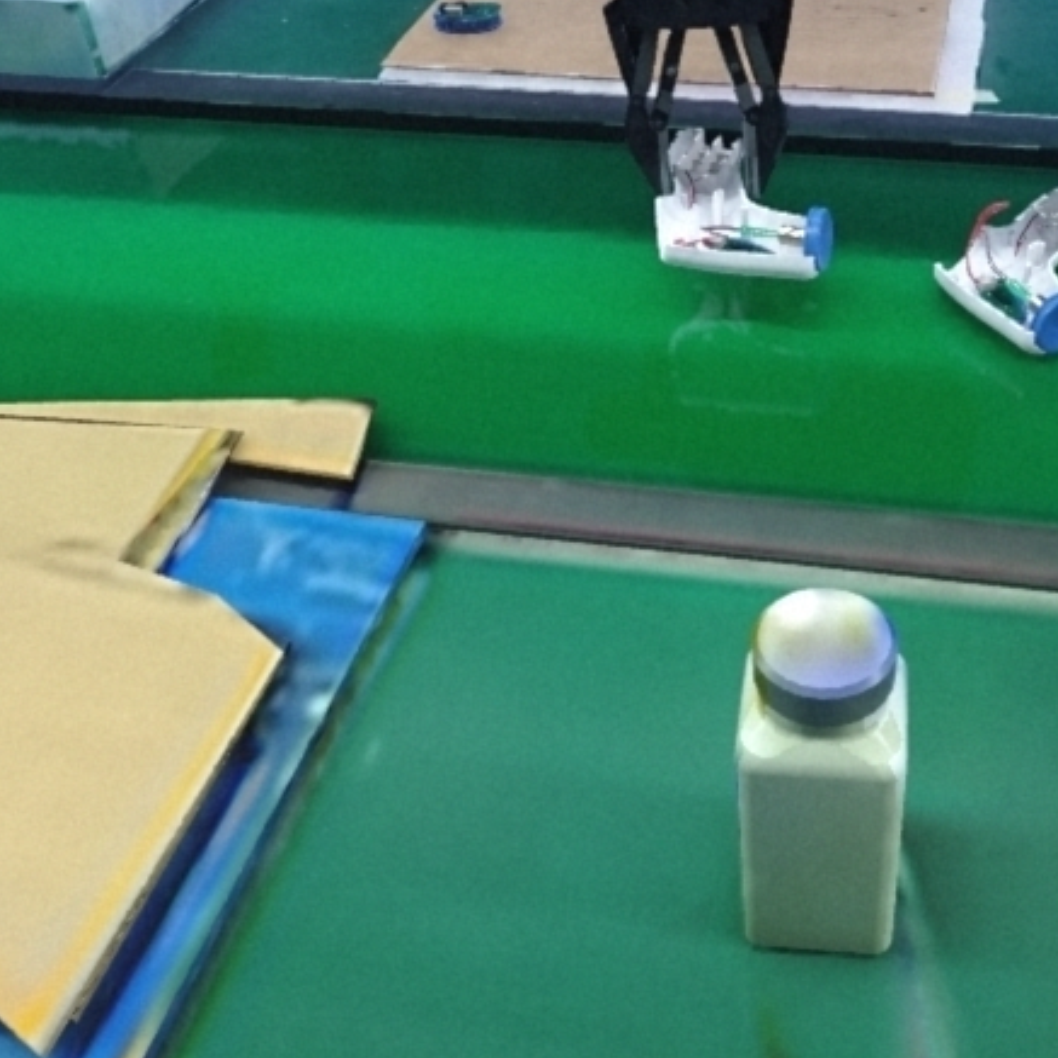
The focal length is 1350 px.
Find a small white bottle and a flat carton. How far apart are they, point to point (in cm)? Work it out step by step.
Small white bottle: pixel (790, 865), depth ≈ 40.0 cm
Flat carton: pixel (289, 429), depth ≈ 61.4 cm
Gap across the image ≈ 26.0 cm
Depth gap = 61.4 − 40.0 = 21.4 cm
Total distance = √(gap across the image² + depth gap²) = √(26.0² + 21.4²) = 33.7 cm
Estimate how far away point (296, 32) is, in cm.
95.1
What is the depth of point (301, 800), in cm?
48.4
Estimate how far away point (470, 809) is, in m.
0.48
